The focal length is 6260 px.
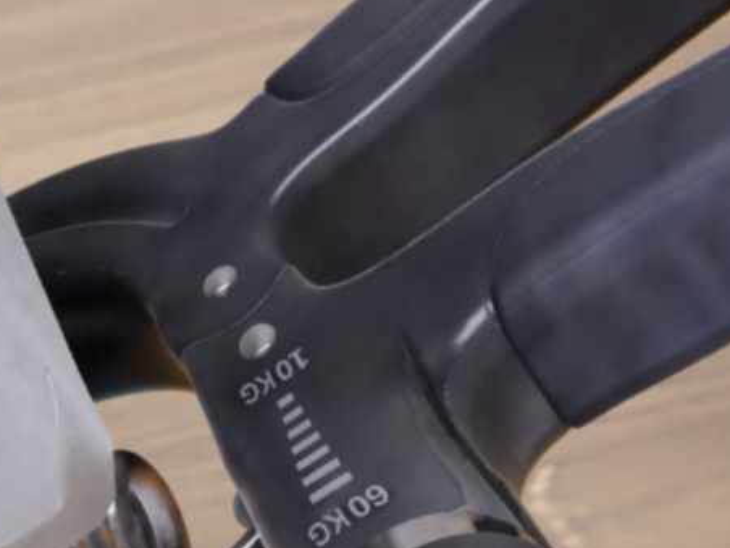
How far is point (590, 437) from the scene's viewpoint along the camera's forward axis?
0.754m

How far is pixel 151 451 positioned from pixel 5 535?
0.270m

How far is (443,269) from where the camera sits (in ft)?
1.818

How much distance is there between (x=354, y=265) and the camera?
58.3cm

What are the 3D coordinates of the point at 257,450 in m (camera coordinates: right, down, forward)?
(-0.009, 0.015, 0.547)

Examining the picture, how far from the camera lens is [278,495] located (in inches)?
21.29

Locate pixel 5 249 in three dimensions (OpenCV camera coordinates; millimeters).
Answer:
(-29, -2, 505)

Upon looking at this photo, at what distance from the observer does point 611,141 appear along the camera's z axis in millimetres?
554

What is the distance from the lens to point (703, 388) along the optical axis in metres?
0.760

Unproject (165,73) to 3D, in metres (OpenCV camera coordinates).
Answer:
(-0.026, -0.026, 0.826)

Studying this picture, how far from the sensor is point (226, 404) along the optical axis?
55.5 cm

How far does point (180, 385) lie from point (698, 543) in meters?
0.158

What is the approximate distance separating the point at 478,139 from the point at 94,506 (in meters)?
0.101

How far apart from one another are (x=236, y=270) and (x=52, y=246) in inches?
1.00

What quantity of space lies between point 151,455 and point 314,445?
0.214m

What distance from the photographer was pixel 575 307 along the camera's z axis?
54.8cm

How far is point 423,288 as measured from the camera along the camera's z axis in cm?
55.3

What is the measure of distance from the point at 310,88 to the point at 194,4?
256 mm
